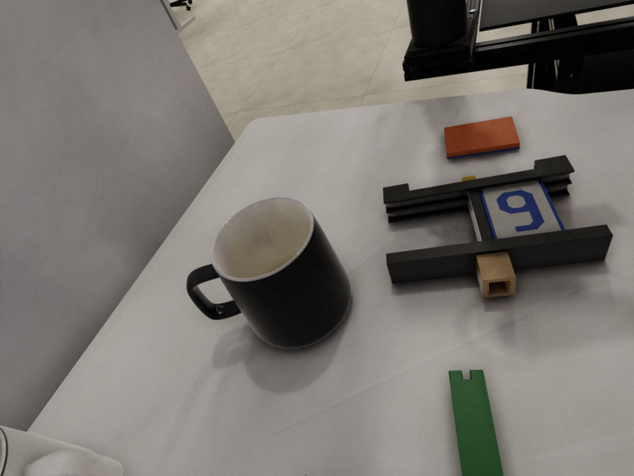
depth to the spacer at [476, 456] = 0.208m
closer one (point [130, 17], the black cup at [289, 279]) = The black cup at [289, 279]
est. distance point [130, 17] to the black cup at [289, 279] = 0.430m
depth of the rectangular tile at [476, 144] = 0.404m
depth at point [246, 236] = 0.327m
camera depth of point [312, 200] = 0.438m
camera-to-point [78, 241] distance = 0.419m
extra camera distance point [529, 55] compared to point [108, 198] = 0.090m
